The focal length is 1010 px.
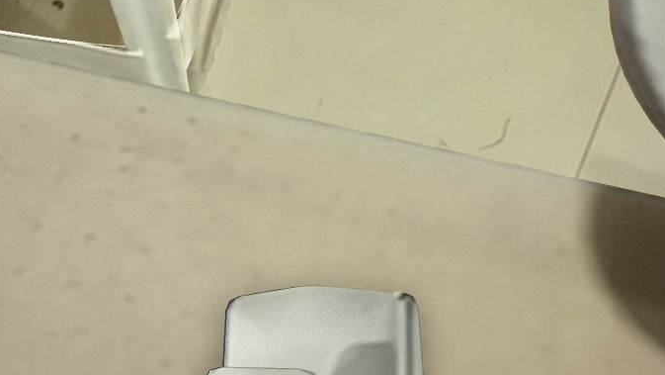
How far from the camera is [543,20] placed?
138.8cm

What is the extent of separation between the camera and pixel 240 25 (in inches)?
53.93

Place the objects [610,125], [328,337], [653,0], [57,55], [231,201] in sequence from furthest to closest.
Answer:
[610,125]
[57,55]
[231,201]
[328,337]
[653,0]

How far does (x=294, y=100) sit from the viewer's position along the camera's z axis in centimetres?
130.8

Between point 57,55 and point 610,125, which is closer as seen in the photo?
point 57,55

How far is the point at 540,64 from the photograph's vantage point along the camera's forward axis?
1.349 meters

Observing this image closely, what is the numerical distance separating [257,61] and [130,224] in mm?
1129

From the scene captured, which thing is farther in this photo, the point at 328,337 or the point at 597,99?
the point at 597,99

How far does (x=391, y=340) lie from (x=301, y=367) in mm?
19

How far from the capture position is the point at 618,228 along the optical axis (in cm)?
22.7

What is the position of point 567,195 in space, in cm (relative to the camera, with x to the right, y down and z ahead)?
(5.3, 0.2, 23.1)

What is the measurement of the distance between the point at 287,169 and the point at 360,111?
42.29 inches

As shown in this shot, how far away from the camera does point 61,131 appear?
0.237 m

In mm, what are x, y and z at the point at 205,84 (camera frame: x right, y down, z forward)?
(-167, -134, 1317)

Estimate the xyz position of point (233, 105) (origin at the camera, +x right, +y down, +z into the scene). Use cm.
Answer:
(-2.4, -2.0, 24.3)

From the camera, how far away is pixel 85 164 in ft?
0.762

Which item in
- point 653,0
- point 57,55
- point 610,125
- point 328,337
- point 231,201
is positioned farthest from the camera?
point 610,125

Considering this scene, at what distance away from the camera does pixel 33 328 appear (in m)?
0.211

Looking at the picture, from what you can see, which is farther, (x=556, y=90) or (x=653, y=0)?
(x=556, y=90)

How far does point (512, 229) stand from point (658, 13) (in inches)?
3.12

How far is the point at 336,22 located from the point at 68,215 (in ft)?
3.858

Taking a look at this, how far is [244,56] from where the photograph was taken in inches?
52.84

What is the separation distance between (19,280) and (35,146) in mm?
35
